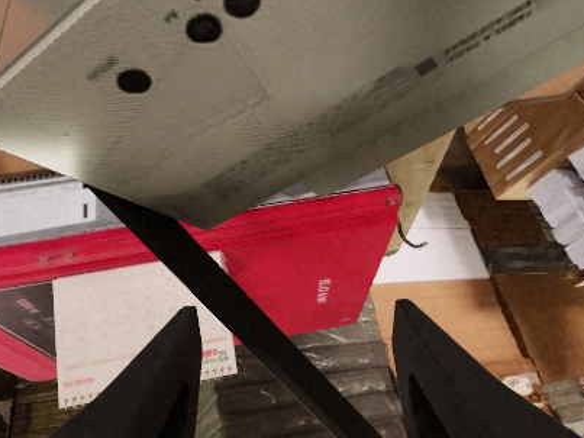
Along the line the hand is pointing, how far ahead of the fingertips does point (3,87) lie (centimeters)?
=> Approx. 7.8 centimeters.
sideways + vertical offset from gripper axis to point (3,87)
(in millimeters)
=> Go 97 millimeters left and 30 millimeters up.
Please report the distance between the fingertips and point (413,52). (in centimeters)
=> It's 12.2 centimeters.
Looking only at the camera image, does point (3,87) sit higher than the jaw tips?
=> Yes.
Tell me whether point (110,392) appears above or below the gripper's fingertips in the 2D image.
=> Point (110,392) appears below the gripper's fingertips in the 2D image.
